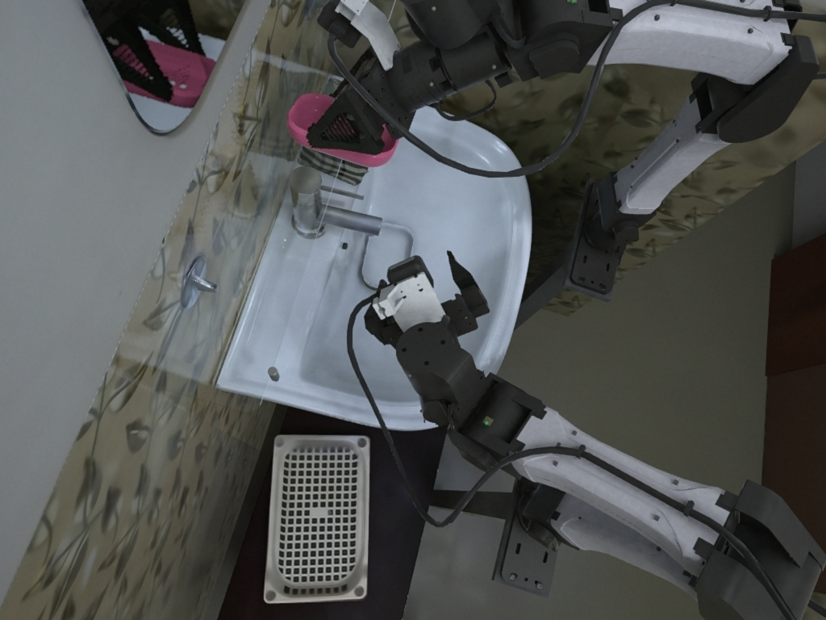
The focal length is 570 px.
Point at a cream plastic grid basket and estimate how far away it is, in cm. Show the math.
Position in the image: (307, 507)
Endpoints: (269, 518), (368, 520)
Span in the image = √((368 − 269)² + (520 − 518)²) = 99 px
True span ≈ 17.3 cm
Depth = focal length × true span / span in the image = 570 × 17.3 / 99 = 99.6 cm
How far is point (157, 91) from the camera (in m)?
0.395
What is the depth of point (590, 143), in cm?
100.8
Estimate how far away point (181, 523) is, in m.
0.856
